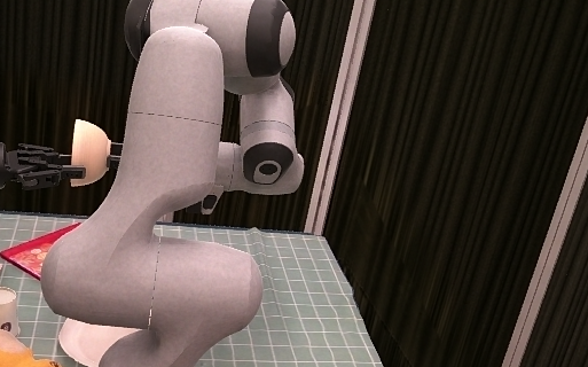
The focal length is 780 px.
Q: distance between point (10, 96) and point (334, 170) (feet)? Answer: 3 feet
what is distance of the beige bowl located at (85, 153) to the camera
Use feet. Answer: 4 feet
What's the depth to point (334, 170) (feet)? Answer: 6 feet
What depth does the camera see point (561, 208) at (feet)? Answer: 6 feet
What's the depth of point (486, 61) in this frame (feet)? Answer: 6 feet
How far into the scene is point (10, 96), counting from the camera (feet)? Answer: 7 feet
